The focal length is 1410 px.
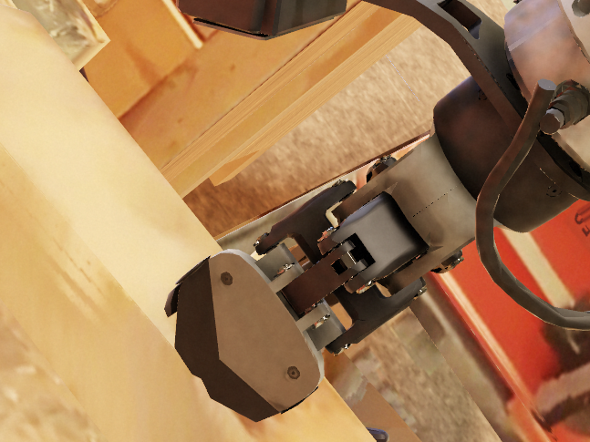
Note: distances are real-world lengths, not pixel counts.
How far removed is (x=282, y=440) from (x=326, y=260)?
113mm

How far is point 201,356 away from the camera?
1.654ft

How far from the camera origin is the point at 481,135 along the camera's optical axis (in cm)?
46.8

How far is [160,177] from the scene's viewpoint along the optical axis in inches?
23.38

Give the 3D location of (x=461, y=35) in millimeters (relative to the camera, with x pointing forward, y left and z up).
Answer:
(459, -54, 60)

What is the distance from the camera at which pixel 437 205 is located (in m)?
0.47

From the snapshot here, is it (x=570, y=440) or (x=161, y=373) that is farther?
(x=570, y=440)

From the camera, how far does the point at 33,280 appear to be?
1.850ft

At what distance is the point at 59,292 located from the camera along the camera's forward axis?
0.56 meters

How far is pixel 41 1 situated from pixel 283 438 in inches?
11.46

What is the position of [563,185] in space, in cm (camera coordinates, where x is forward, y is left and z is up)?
(46.3, -8.8, 1.2)

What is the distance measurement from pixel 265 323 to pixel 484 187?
0.10 m

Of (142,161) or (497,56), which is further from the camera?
(142,161)

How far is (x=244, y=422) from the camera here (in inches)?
21.61

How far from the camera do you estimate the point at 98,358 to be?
563 mm

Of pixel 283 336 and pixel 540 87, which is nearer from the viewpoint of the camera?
pixel 540 87

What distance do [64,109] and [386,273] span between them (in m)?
0.18
